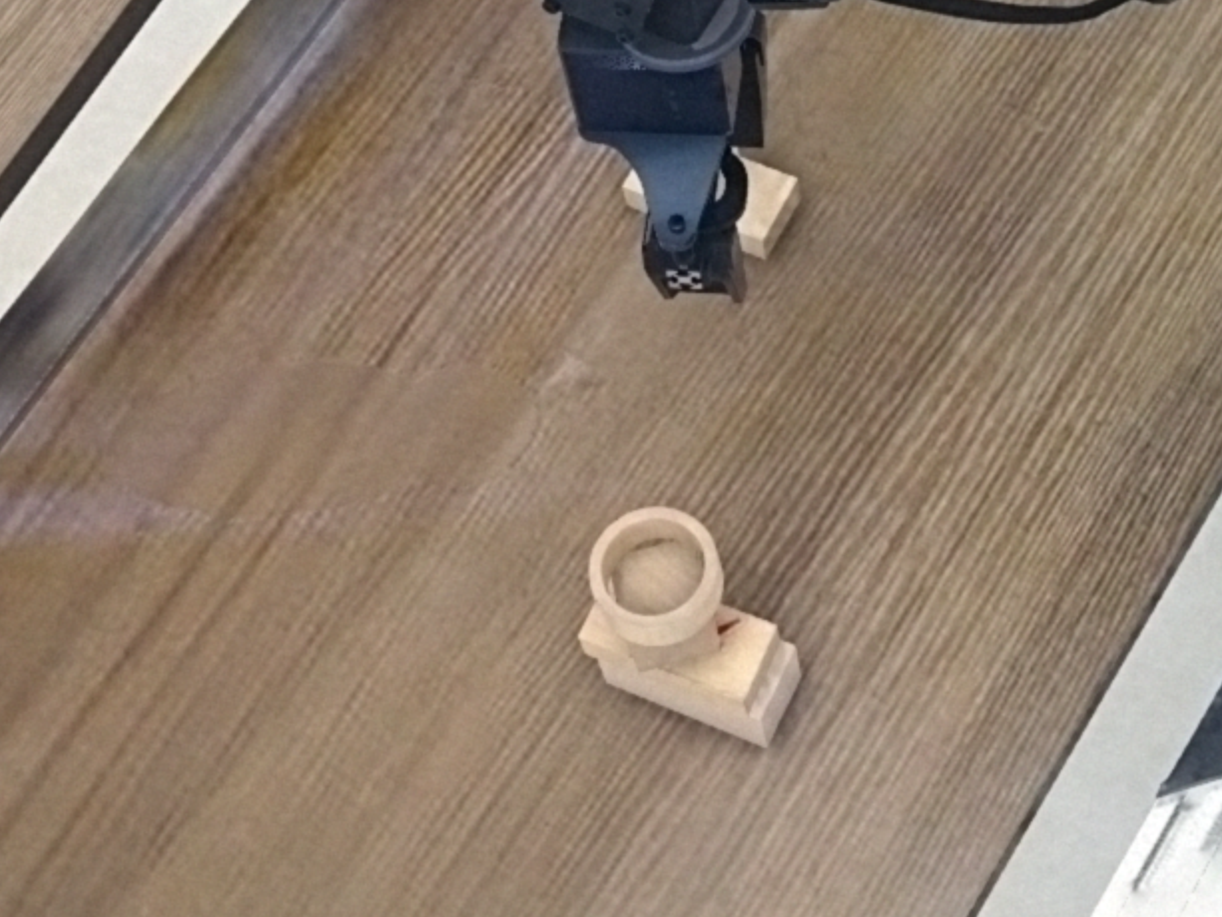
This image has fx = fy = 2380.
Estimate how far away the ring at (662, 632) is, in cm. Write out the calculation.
Real size ~ 4.4 cm
Edges: (633, 510), (677, 641)
Size in pixels = sqrt((677 - 633)**2 + (641 - 510)**2) = 138 px
Distance from the camera = focal length * real size / size in pixels = 2380 * 4.4 / 138 = 75.9 cm
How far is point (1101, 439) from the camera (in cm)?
83.5
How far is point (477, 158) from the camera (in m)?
0.941
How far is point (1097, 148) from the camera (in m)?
0.886
